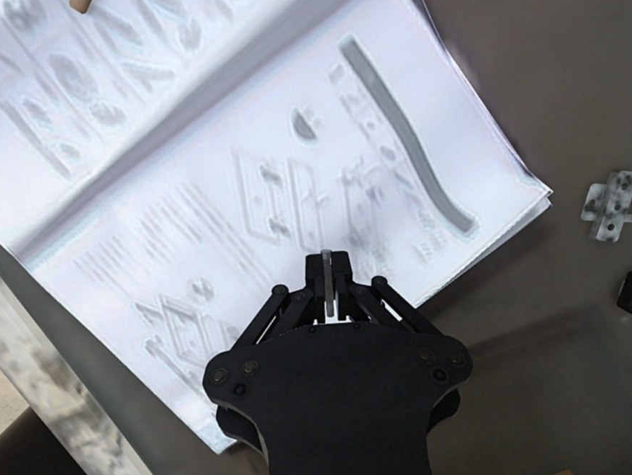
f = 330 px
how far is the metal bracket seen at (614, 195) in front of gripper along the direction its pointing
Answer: The forward offset of the metal bracket seen at (614, 195) from the gripper's fingertips along the gripper's axis is 1.7 in.
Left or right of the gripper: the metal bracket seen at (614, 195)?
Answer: Aligning the TCP with the metal bracket seen at (614, 195) requires a shift to the right.
